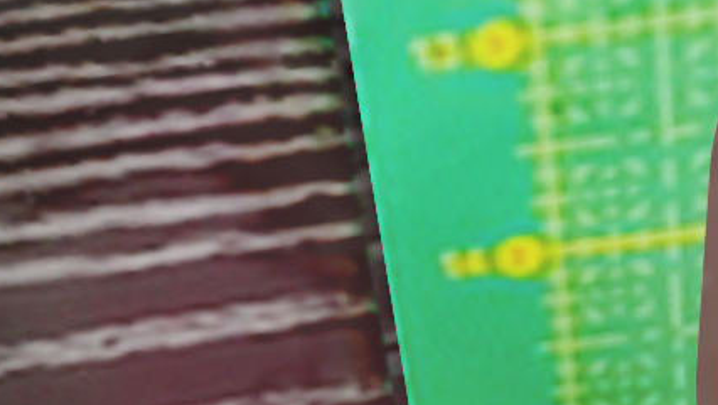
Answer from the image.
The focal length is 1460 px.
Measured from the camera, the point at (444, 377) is 167 millimeters away.
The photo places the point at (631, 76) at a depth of 148 millimeters.
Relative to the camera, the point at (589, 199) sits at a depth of 155 millimeters.
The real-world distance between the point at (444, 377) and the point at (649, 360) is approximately 23 millimeters.
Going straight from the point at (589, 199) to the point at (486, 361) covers 23 millimeters.
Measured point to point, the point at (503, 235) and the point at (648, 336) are 21 millimeters apart.
